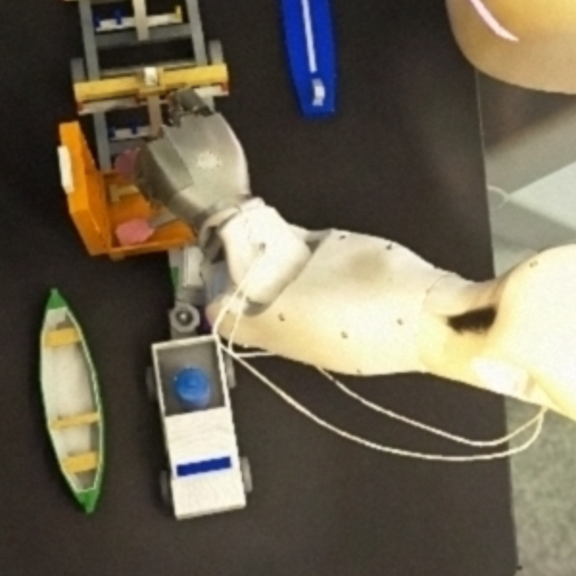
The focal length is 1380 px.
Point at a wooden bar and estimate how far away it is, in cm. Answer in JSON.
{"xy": [194, 79], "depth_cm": 136.5}
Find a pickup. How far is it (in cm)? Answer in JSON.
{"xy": [216, 486], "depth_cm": 136.1}
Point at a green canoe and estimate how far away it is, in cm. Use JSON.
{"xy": [62, 388], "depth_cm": 143.1}
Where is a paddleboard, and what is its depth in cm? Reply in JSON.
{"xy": [306, 47], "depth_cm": 158.9}
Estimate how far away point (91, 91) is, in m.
1.351
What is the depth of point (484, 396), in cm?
146.8
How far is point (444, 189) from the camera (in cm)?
155.3
